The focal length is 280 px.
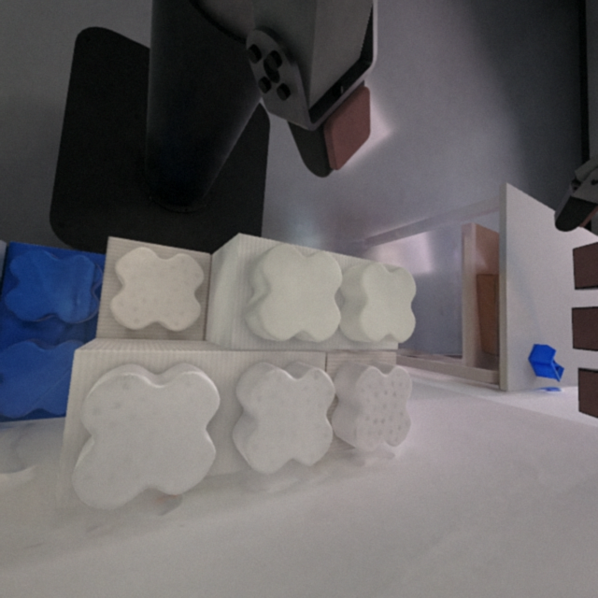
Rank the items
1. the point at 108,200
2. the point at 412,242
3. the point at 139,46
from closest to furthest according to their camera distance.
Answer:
1. the point at 108,200
2. the point at 139,46
3. the point at 412,242

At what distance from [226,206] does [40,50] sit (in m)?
0.89

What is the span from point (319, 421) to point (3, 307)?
551 mm

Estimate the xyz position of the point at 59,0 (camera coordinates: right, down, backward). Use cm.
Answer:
(-86.2, -107.3, -101.4)

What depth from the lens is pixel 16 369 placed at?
0.44 metres

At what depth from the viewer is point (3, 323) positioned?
47.1cm

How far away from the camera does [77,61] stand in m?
0.70

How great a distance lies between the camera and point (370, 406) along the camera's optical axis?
39.9cm

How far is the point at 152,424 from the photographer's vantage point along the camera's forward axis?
266 mm

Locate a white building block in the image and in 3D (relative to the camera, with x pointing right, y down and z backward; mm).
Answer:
(370, 297), at (103, -2, -407)

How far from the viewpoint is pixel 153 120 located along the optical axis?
507 mm

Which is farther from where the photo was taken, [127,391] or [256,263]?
[256,263]

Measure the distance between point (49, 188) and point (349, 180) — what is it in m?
1.38

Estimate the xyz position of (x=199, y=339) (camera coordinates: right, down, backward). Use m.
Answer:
(-0.169, 0.069, -0.479)

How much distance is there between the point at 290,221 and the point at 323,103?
1.39 meters

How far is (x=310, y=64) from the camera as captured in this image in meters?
0.07

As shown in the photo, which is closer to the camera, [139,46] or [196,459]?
[196,459]

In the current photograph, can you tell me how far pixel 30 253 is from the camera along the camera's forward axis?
1.498ft
